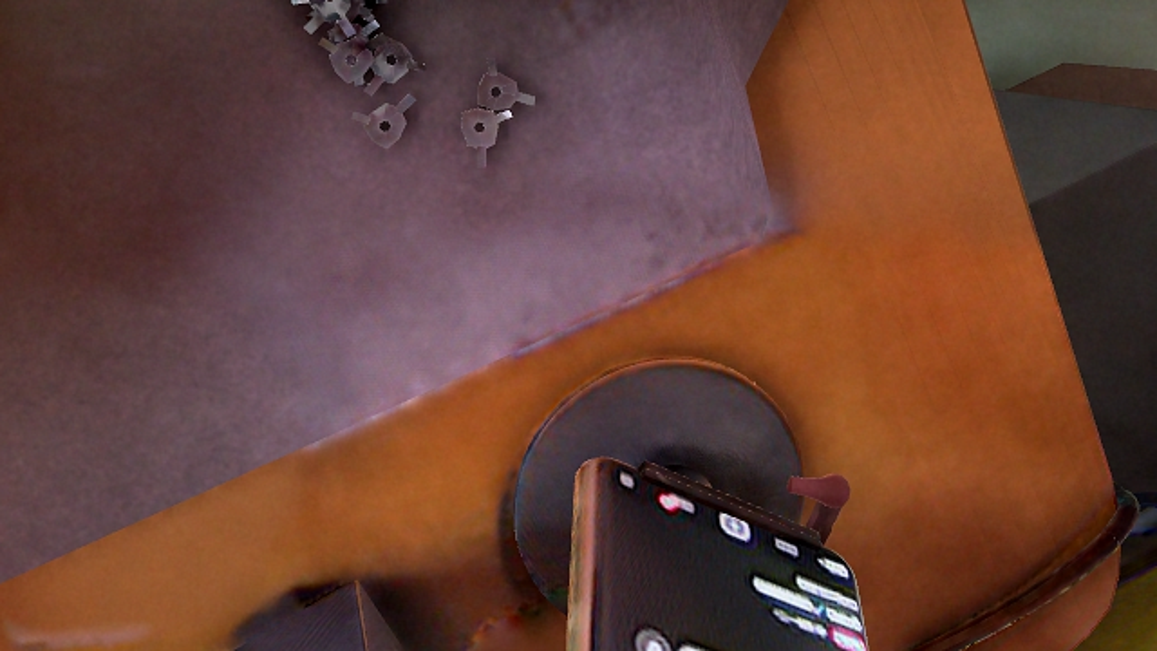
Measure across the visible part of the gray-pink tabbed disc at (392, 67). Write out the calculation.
Real size ~ 1.4 cm
Endpoints: (369, 93), (408, 50)
Size in the image = sqrt((408 - 369)**2 + (93 - 50)**2) = 58 px
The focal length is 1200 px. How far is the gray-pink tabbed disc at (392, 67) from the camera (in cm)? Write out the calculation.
Distance = focal length * real size / size in the image = 1200 * 1.4 / 58 = 29.0 cm
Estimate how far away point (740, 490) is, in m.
0.324
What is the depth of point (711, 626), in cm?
24.5
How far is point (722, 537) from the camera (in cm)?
26.6
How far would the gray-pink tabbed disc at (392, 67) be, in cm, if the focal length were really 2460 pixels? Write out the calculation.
Distance = focal length * real size / size in the image = 2460 * 1.4 / 58 = 59.4 cm
